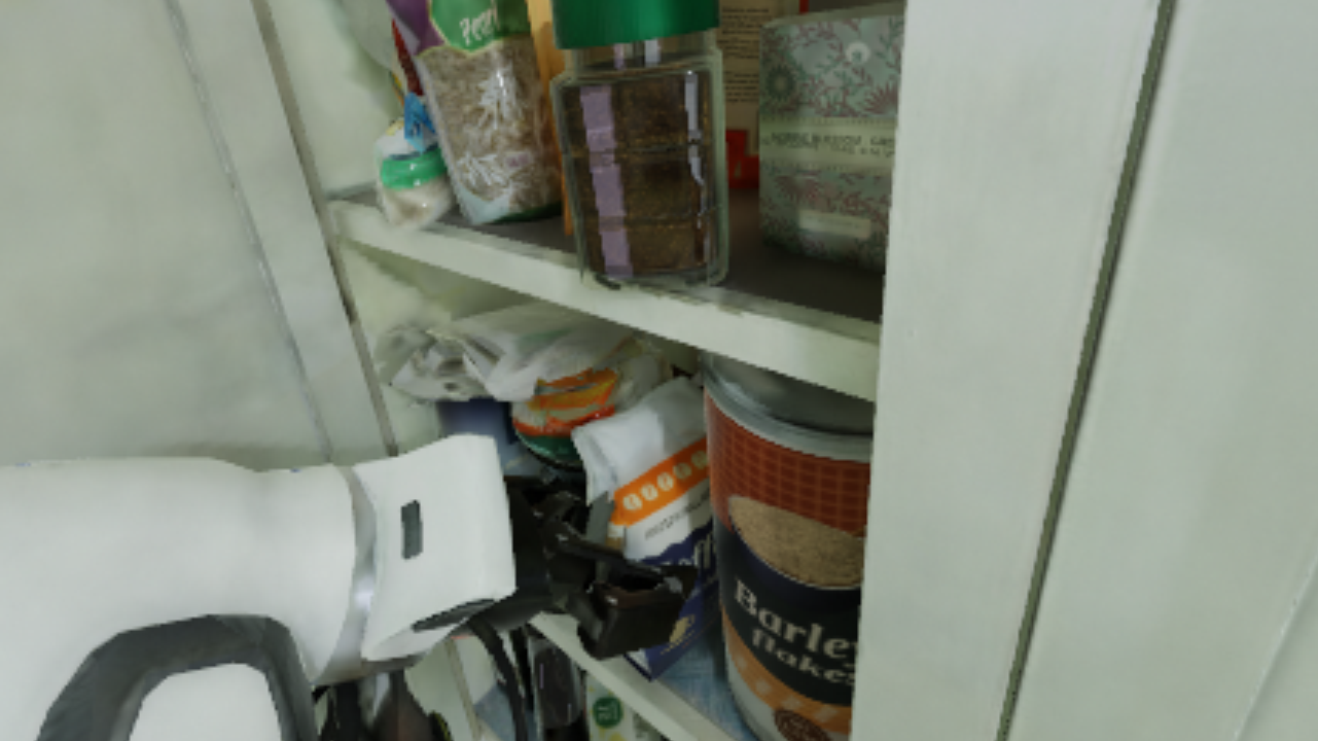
### Can I get the width of the coffee jar near (674,134) (centimetres)? No need to be exact.
Around 6 centimeters.

### How far is the coffee jar near (674,134) from where the picture was taken (centimetres)? No need to be exact.
Around 23 centimeters.

### How long is the coffee jar near (674,134) at its longest point (centimetres)? No need to be exact.
Around 9 centimeters.

